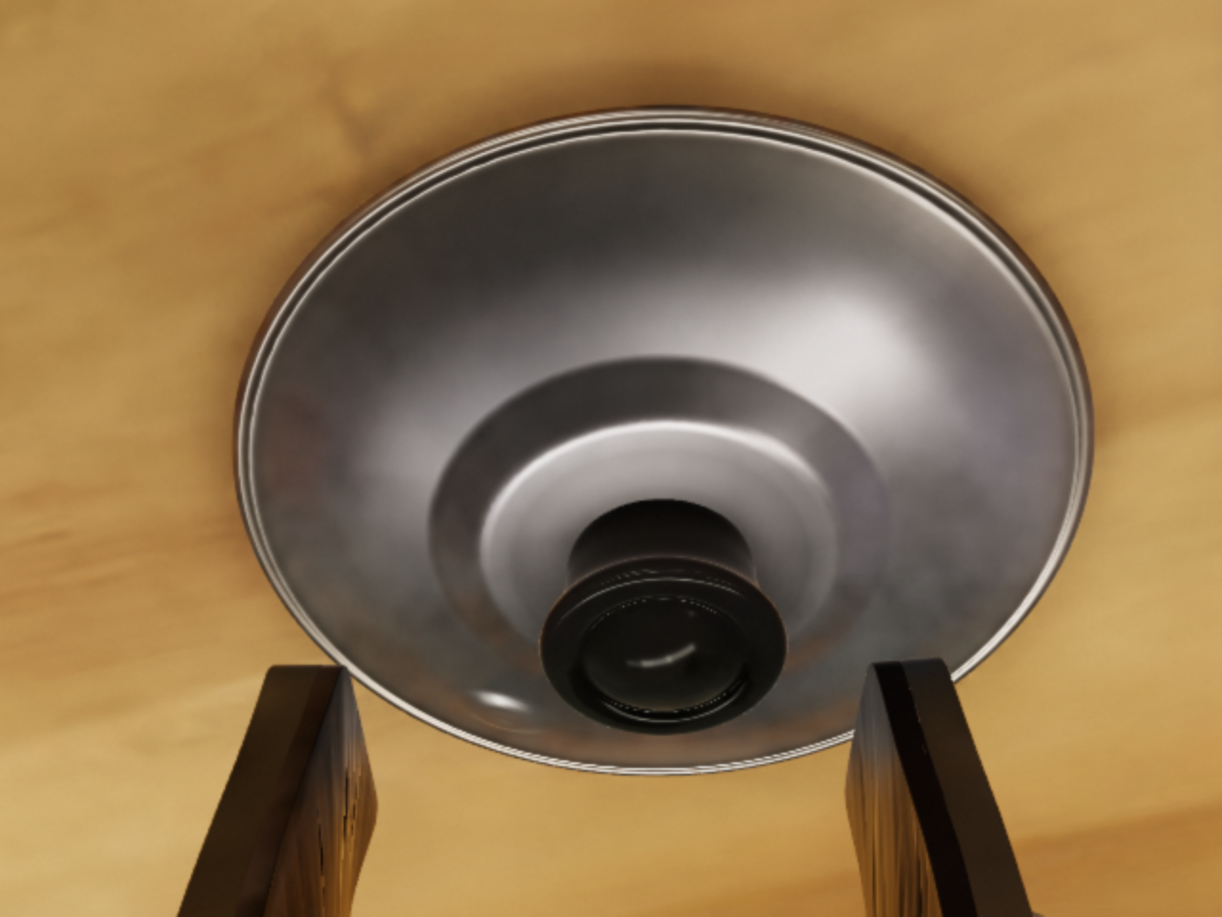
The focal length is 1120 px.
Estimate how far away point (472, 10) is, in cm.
10.1
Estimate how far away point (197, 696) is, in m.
0.160
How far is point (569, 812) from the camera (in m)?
0.176
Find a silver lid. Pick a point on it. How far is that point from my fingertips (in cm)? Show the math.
Where the fingertips would meet: at (613, 704), depth ~ 11.1 cm
Silver lid: at (636, 453), depth ~ 11.2 cm
Ahead = object depth - fingertip depth = 11.2 - 11.1 = 0.1 cm
Right of the fingertips ~ 0.2 cm
Down from the fingertips ~ -2.5 cm
Total distance = sqrt(ahead**2 + right**2 + down**2) = sqrt(0.1**2 + 0.2**2 + (-2.5)**2) = 2.5 cm
